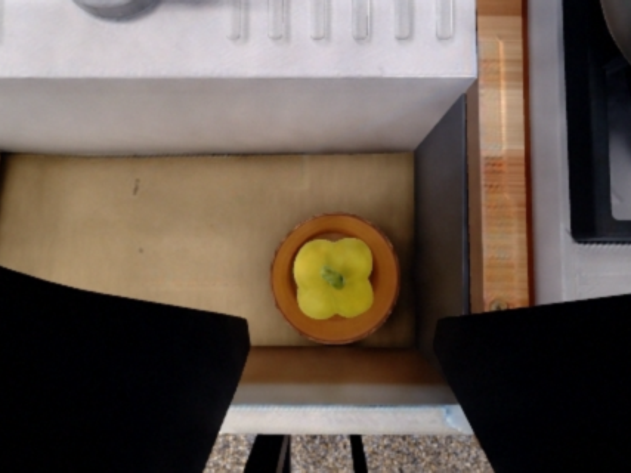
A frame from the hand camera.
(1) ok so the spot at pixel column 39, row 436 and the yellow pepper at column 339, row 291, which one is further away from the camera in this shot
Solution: Ranking the spot at pixel column 39, row 436 and the yellow pepper at column 339, row 291 by depth, the farther comes out as the yellow pepper at column 339, row 291.
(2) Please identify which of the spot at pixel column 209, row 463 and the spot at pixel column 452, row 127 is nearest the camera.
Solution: Looking at the spot at pixel column 209, row 463 and the spot at pixel column 452, row 127, the camera sits closer to the spot at pixel column 452, row 127.
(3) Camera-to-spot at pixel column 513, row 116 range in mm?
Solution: The camera sees the spot at pixel column 513, row 116 at a depth of 120 mm.
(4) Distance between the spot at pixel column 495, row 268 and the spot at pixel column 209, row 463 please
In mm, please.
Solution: Straight-line distance, the spot at pixel column 495, row 268 to the spot at pixel column 209, row 463: 773 mm.
